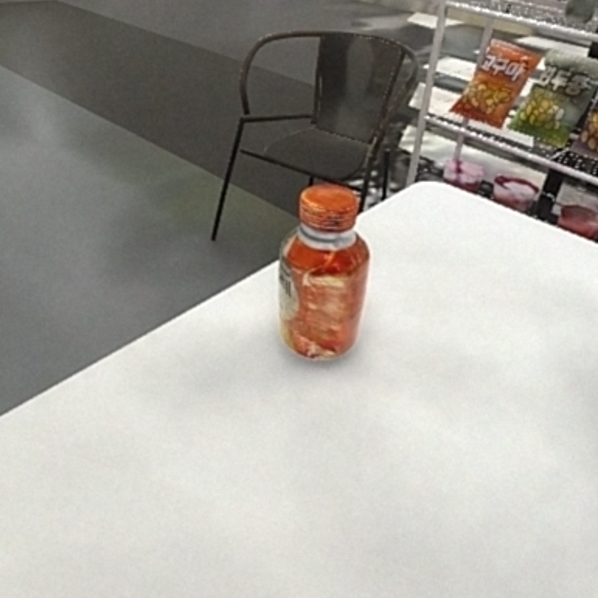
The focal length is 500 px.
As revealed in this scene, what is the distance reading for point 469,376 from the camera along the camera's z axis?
0.390 m

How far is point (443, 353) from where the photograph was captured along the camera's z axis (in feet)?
1.342

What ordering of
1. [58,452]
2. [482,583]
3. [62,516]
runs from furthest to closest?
[58,452] → [62,516] → [482,583]

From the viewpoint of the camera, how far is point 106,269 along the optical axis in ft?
5.877

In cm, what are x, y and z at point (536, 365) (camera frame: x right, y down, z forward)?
(19.5, 5.5, 40.1)

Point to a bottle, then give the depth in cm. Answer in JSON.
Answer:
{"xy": [326, 292], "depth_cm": 34.6}

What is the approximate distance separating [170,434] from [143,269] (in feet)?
5.028

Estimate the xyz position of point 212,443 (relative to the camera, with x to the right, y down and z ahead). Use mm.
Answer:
(-56, 95, 341)

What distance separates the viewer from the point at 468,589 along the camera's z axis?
0.898ft

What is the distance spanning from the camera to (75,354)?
1473 mm

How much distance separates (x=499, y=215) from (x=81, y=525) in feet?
1.694

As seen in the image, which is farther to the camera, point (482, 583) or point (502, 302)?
point (502, 302)

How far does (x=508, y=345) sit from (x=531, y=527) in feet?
0.520

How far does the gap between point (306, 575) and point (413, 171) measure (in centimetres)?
126.6

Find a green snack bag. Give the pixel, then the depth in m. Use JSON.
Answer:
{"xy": [553, 95], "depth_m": 1.196}

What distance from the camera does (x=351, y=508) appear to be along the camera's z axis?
0.308 metres

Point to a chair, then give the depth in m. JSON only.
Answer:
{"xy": [322, 148], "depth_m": 1.793}

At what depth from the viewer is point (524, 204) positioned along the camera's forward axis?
134.8 cm

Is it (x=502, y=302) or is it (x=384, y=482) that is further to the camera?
(x=502, y=302)

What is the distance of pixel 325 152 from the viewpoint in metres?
1.762
